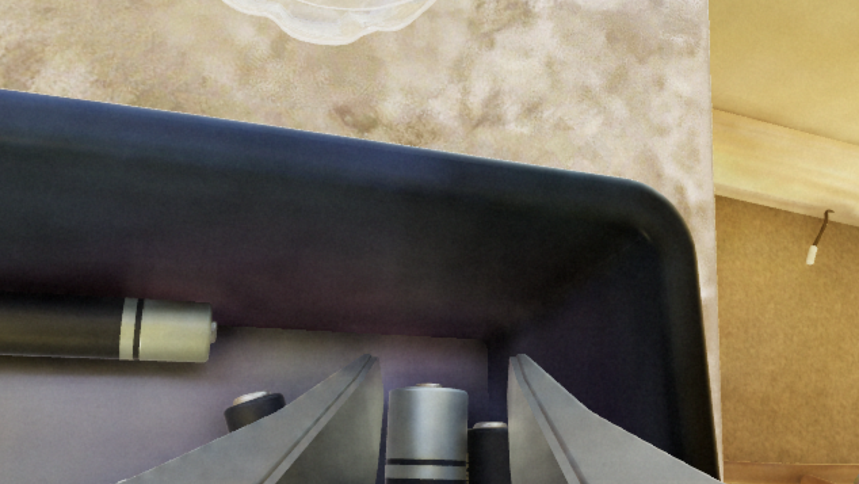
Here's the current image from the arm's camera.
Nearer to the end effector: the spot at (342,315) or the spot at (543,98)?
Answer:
the spot at (342,315)
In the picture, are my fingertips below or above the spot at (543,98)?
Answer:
below
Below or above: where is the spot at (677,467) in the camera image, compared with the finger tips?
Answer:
below
